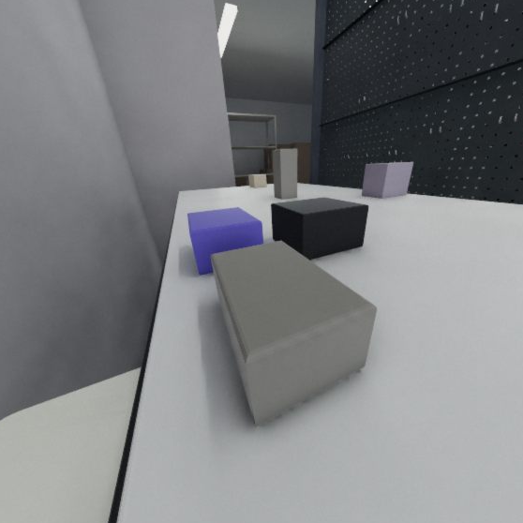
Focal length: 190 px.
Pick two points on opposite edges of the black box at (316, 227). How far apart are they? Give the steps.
Actual span ≈ 10.0 cm
Endpoints: (272, 233), (366, 222)
Span in the image = √((366 − 272)² + (233 − 222)²) = 95 px
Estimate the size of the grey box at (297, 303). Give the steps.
Actual span ≈ 8.2 cm
Endpoints: (280, 241), (322, 390)
Span in the image = √((322 − 280)² + (390 − 241)²) = 155 px
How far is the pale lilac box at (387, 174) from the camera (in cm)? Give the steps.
Actual span ≈ 8.1 cm
Endpoints: (387, 163), (387, 197)
Span in the image = 197 − 163 = 34 px
Distance = focal length × actual span ÷ span in the image = 190 × 8.1 ÷ 34 = 45.3 cm
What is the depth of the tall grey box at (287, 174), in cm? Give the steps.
Actual span ≈ 6.4 cm
Endpoints: (273, 174), (296, 174)
Span in the image = 296 − 273 = 23 px
Distance = focal length × actual span ÷ span in the image = 190 × 6.4 ÷ 23 = 52.9 cm
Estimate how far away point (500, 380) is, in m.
0.078
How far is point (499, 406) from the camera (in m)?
0.070
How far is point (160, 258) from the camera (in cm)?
119.0
